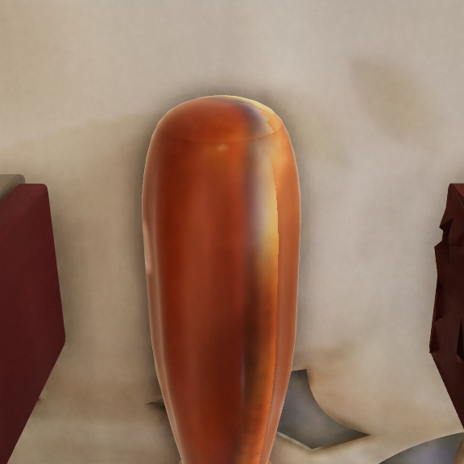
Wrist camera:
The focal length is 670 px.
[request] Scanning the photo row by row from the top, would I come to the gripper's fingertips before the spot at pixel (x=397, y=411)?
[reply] yes
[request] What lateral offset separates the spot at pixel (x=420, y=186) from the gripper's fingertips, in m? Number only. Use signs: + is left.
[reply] -0.024
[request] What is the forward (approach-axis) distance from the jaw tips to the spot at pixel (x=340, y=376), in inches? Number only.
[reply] 0.6
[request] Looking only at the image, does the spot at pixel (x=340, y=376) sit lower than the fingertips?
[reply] yes
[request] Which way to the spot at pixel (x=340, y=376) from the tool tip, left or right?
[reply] right
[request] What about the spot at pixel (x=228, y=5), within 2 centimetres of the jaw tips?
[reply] no
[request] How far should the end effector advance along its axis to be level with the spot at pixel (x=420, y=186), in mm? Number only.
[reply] 16
